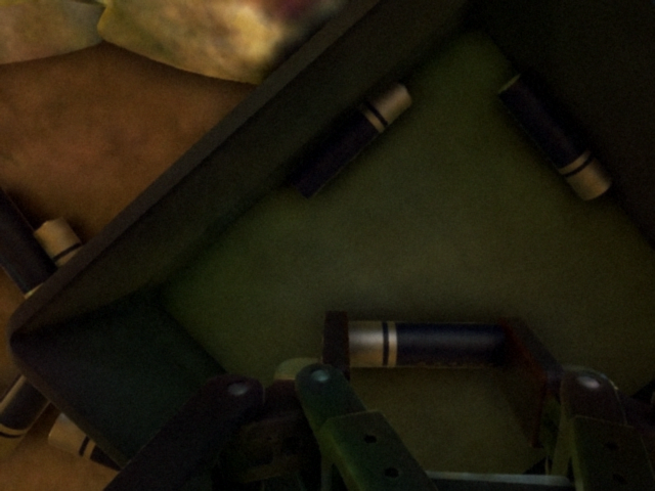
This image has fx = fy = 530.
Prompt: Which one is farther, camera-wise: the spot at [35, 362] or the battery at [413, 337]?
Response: the battery at [413, 337]

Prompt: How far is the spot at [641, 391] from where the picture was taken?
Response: about 18.2cm

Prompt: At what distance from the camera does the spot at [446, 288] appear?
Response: about 17.6cm

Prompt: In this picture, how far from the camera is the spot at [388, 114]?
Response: about 15.5cm

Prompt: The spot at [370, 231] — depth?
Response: about 17.2cm

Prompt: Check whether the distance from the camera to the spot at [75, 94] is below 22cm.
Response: yes

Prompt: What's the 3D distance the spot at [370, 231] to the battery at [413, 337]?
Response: about 3.7cm

